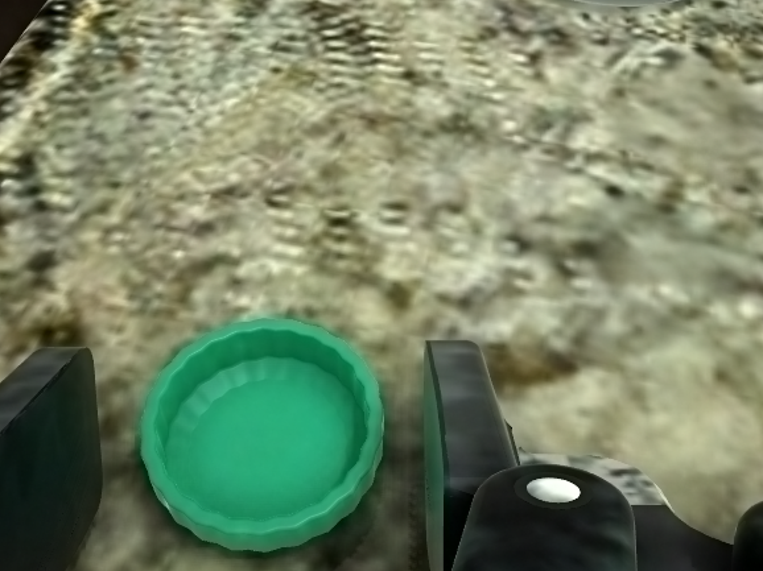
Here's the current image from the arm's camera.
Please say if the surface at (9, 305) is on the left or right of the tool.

left

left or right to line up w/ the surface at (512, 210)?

right

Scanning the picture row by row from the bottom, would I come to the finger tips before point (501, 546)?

no

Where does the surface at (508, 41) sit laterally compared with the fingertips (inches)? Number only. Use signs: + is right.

+1.7

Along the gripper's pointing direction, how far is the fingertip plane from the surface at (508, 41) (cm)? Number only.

8.1

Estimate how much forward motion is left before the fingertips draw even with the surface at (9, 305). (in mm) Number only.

28

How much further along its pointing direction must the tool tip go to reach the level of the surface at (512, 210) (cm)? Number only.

4.3

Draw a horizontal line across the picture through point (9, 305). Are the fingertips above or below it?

below

